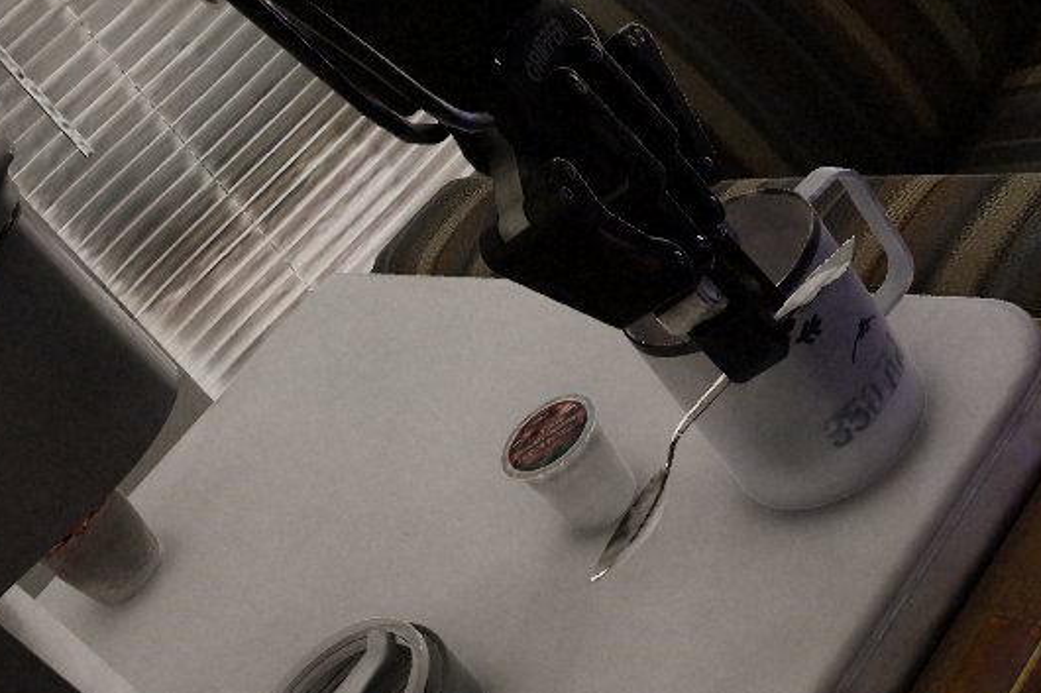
The range from the camera to the white coffee pod at (556, 430) is 0.68 m.
Taking its longest dimension, the white coffee pod at (556, 430) measures about 0.06 m.
Width-wise, the white coffee pod at (556, 430) comes in at 0.04 m.
